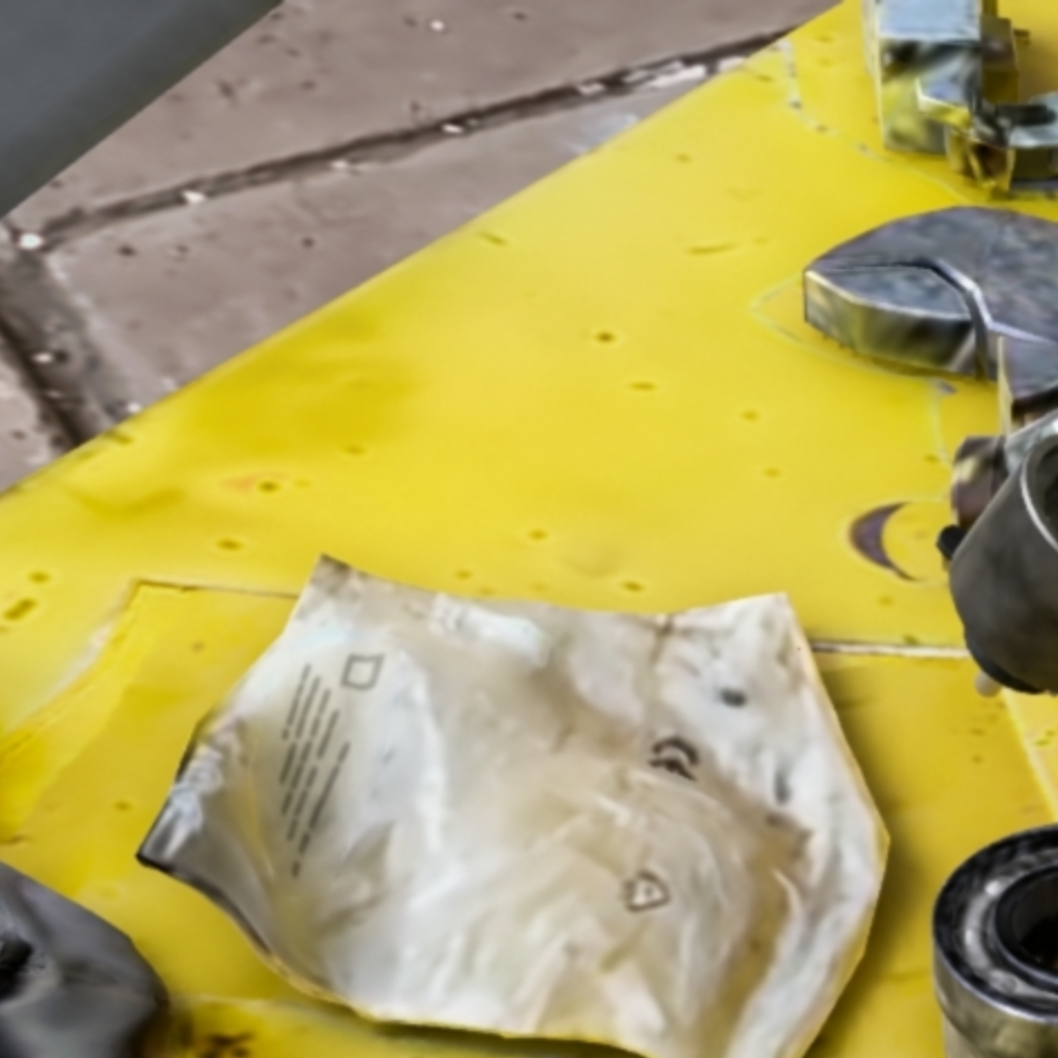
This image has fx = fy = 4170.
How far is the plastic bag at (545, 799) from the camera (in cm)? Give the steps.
True size ≈ 13.1 cm
Edges: (192, 728), (885, 869)
Size in the image = sqrt((885 - 192)^2 + (869 - 728)^2) = 707 px
Depth = focal length * true size / size in the image = 4170 * 13.1 / 707 = 77.3 cm
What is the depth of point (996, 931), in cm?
70.4
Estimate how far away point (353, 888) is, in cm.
75.4
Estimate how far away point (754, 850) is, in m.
0.756
